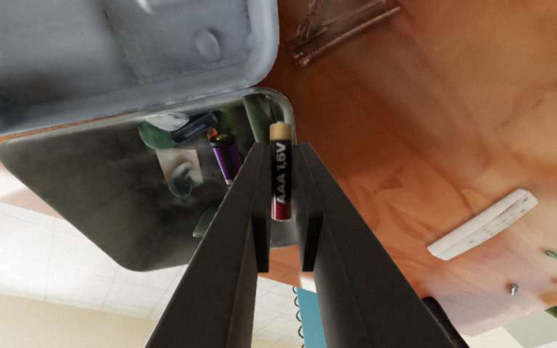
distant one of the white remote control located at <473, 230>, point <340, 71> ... The white remote control located at <473, 230>.
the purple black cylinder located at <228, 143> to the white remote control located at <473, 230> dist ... 361 mm.
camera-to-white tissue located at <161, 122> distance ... 130 mm.
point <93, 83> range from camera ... 96 mm.
